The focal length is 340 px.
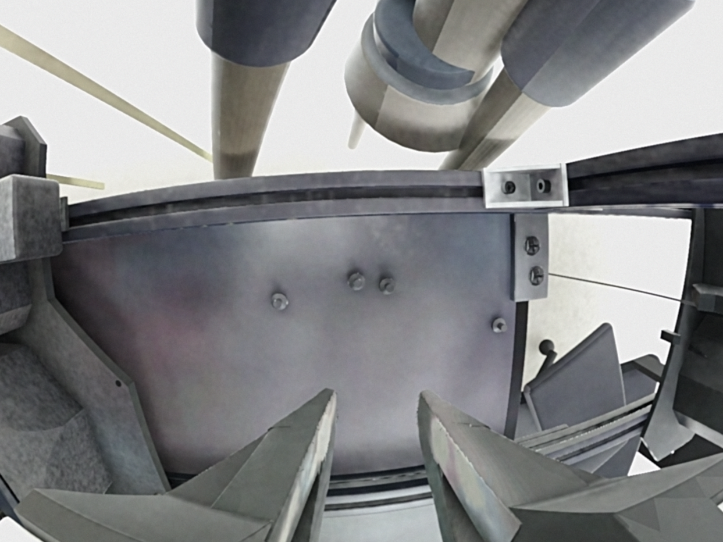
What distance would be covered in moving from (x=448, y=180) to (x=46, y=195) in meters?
0.192

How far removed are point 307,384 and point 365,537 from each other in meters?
0.135

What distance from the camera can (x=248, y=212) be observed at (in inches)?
5.57

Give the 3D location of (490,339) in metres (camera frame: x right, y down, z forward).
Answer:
(0.073, 0.039, 0.183)

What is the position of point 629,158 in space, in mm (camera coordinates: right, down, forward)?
(93, -39, 88)

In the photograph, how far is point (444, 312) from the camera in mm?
178

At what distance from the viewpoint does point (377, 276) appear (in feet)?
0.563

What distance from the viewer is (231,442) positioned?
17.5 cm

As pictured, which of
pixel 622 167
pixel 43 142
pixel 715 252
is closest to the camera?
pixel 622 167

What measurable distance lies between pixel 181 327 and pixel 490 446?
6.35 inches

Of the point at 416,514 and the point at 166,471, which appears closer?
the point at 166,471

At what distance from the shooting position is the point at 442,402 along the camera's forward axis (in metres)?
0.085

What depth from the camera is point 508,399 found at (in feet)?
0.624

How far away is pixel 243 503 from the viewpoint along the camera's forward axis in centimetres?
4.0

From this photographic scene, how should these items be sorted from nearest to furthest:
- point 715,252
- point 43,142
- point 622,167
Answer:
point 622,167
point 43,142
point 715,252

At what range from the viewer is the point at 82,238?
13.3 cm

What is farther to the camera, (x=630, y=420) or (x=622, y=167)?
(x=630, y=420)

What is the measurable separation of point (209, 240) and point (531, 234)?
6.71 inches

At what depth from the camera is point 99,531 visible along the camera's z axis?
0.019 meters

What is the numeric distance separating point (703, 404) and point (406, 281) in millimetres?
259

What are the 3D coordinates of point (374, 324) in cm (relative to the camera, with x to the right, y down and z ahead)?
(0.7, 2.7, 17.5)

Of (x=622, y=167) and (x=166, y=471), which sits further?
(x=166, y=471)

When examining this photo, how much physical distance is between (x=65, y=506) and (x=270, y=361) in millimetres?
154
